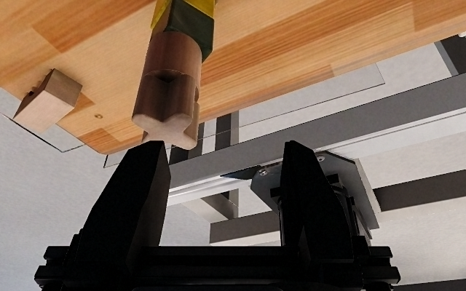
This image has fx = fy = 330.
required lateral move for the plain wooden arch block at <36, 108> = Left
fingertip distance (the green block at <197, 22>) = 9 centimetres
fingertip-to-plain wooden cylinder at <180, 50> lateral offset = 2 centimetres left
